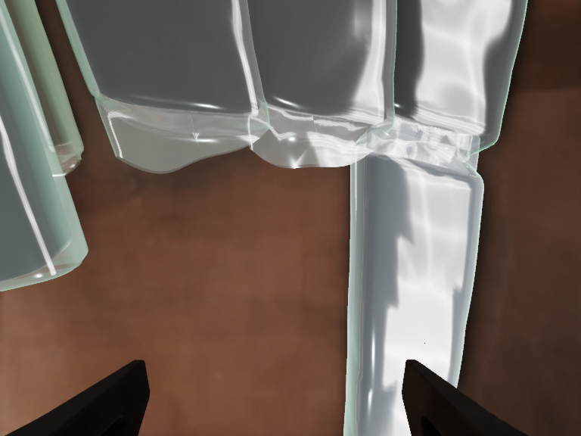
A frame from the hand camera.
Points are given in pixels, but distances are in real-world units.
measured distance pixel (323, 319) to pixel (515, 369):
86 mm
pixel (139, 245) distance from lens:
145 mm
pixel (314, 353) vs pixel (90, 174) farther:
Pixel (314, 353)
more distant of pixel (323, 319) / pixel (515, 369):
Pixel (323, 319)
nearest pick (pixel (532, 68), pixel (172, 360)):
Pixel (532, 68)
distance pixel (90, 174) to pixel (139, 245):
35 mm
